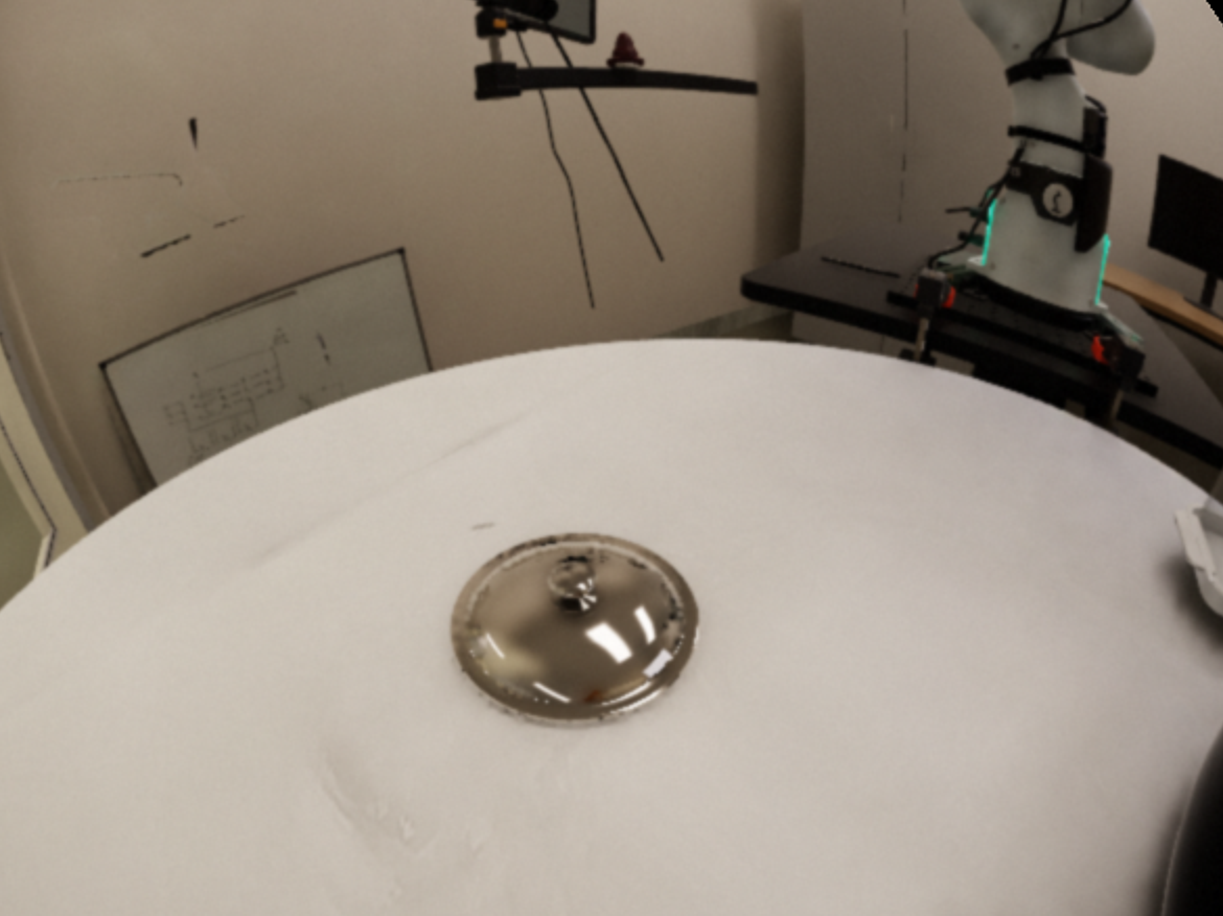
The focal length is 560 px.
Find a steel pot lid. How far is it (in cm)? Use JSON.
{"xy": [573, 666], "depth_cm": 18.1}
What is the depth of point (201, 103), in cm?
100.7
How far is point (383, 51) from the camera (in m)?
1.199
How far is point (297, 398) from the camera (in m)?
1.487
